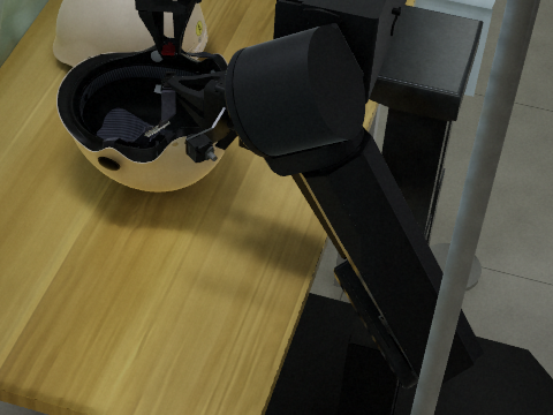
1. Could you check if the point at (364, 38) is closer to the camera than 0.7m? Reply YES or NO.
NO
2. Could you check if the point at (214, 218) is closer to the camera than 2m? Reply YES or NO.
YES
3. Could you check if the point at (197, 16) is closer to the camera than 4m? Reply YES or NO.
YES
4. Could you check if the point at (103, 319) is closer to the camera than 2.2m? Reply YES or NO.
YES
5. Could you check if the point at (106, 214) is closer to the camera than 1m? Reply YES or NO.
NO
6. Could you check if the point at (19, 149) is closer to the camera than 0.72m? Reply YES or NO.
NO
